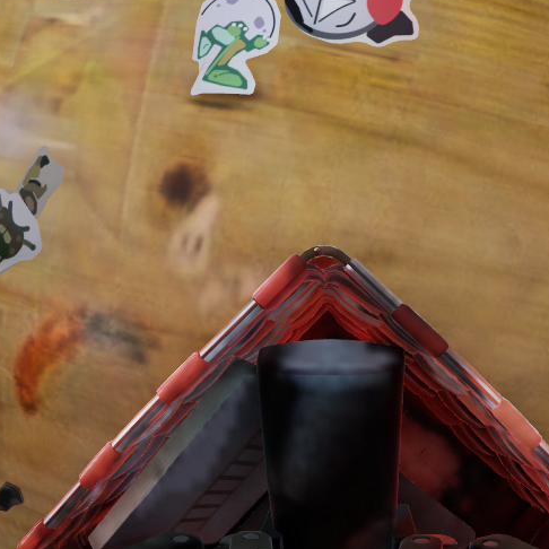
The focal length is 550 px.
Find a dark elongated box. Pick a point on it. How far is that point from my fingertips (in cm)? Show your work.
Where the fingertips would meet: at (339, 531), depth ≈ 18.2 cm
Dark elongated box: at (346, 548), depth ≈ 14.9 cm
Forward = object depth - fingertip depth = 14.9 - 18.2 = -3.3 cm
Right of the fingertips ≈ 0.2 cm
Down from the fingertips ≈ -1.1 cm
Total distance = sqrt(forward^2 + right^2 + down^2) = sqrt((-3.3)^2 + 0.2^2 + (-1.1)^2) = 3.5 cm
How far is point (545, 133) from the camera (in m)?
0.21
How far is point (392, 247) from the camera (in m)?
0.21
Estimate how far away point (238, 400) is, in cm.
13.7
